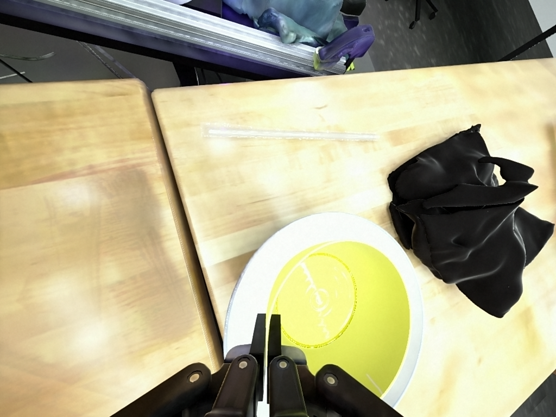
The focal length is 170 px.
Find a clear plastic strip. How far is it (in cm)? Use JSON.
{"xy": [244, 131], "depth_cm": 19.6}
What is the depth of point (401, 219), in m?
0.234
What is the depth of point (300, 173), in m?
0.218
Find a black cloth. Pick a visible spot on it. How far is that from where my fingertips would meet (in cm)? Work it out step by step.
Where the fingertips would meet: pixel (269, 329), depth ≈ 11.4 cm
Black cloth: pixel (461, 186), depth ≈ 20.6 cm
Forward = object depth - fingertip depth = 20.6 - 11.4 = 9.2 cm
Right of the fingertips ≈ 23.4 cm
Down from the fingertips ≈ -11.1 cm
Straight-line distance = √(forward² + right² + down²) = √(9.2² + 23.4² + (-11.1)²) = 27.5 cm
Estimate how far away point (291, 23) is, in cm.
22.7
